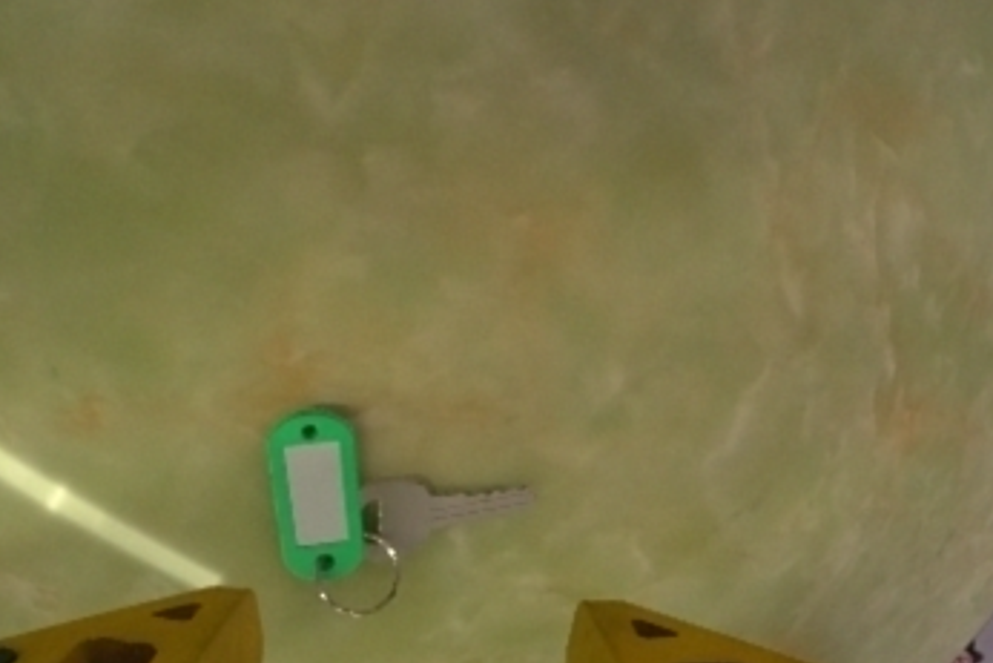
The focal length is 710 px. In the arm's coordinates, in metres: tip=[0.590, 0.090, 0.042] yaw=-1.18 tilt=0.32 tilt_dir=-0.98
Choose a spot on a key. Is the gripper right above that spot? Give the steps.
Key: at (406, 506)
Where the gripper would land: (321, 386)
Error right in the image ~ 0.022 m
Error up in the image ~ -0.036 m
Image right, in the arm's axes = (cos(yaw), sin(yaw)) = (cos(-1.18), sin(-1.18)) = (0.381, -0.925)
Image up, in the arm's axes = (-sin(yaw), cos(yaw)) = (0.925, 0.381)
Move = error right * image right + error up * image up = 0.022 * (0.381, -0.925) + (-0.036) * (0.925, 0.381) = (-0.025, -0.034) m
Goal = tip + move = (0.590, 0.090) + (-0.025, -0.034) = (0.565, 0.056) m
Distance to move = sqrt((-0.025)**2 + (-0.034)**2) = 0.042 m
Lined up (within 0.02 m)? 0.042 >= 0.02, so no
